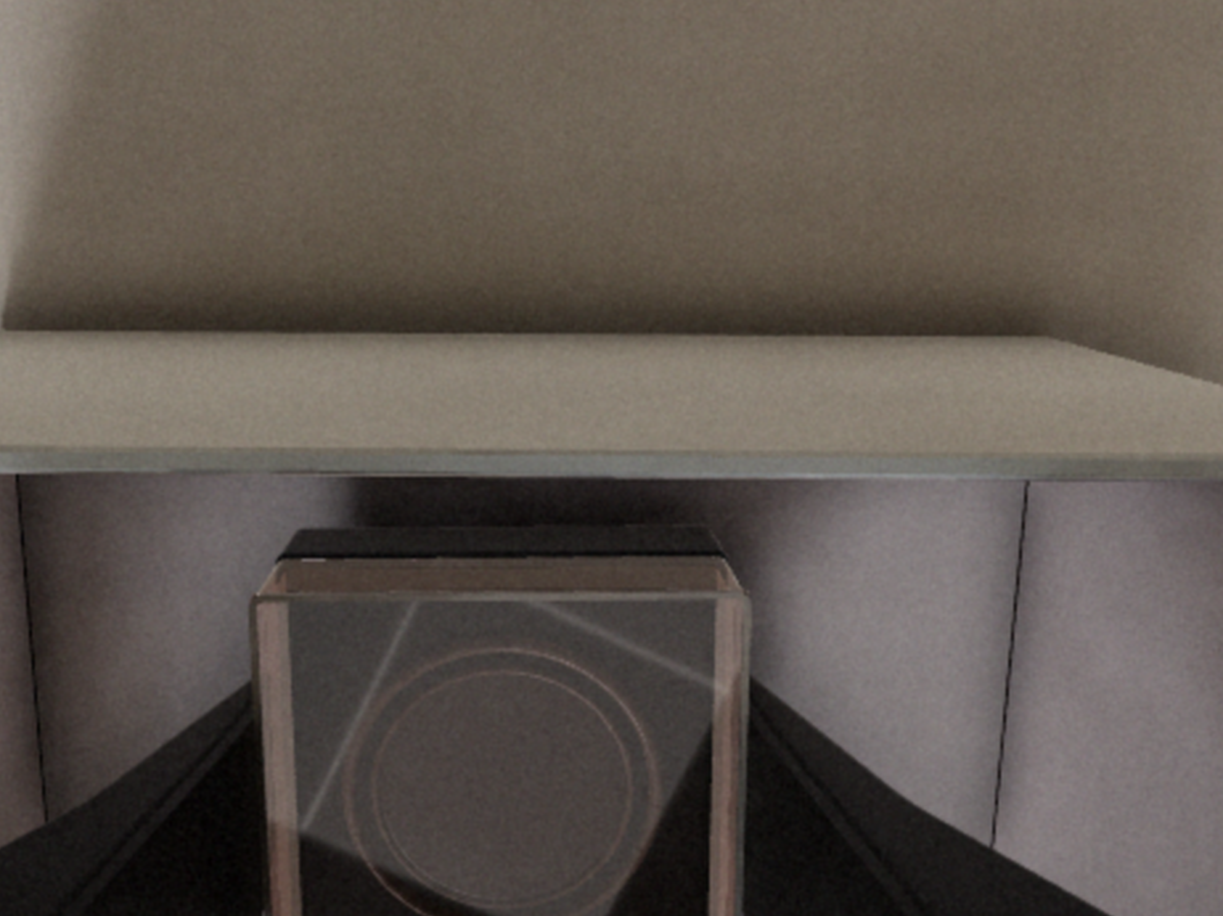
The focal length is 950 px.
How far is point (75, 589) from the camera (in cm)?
10.5
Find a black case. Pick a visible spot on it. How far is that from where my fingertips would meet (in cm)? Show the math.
Where the fingertips would meet: pixel (509, 737), depth ≈ 9.4 cm
Black case: pixel (448, 808), depth ≈ 8.2 cm
Ahead = object depth − fingertip depth = 8.2 − 9.4 = -1.2 cm
Right of the fingertips ≈ -0.5 cm
Down from the fingertips ≈ 0.2 cm
Straight-line distance = √(ahead² + right² + down²) = √((-1.2)² + (-0.5)² + 0.2²) = 1.3 cm
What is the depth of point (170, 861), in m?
0.07
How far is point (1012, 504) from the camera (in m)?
0.10
